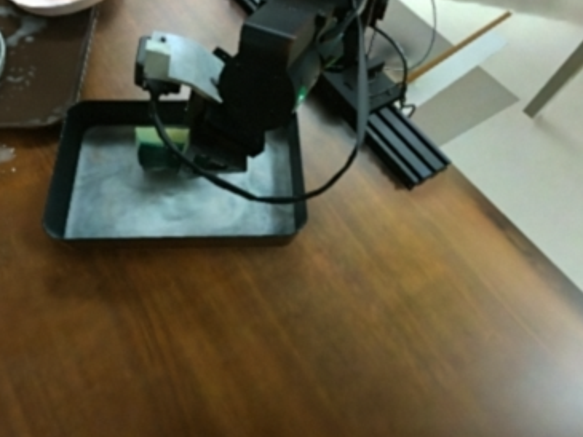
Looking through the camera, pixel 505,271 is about 48.3 cm away.
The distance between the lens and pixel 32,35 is 58.6 cm.
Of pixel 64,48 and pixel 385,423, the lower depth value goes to pixel 385,423.
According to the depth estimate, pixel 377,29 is 49.9 cm from the camera.
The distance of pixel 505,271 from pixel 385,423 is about 21.5 cm.
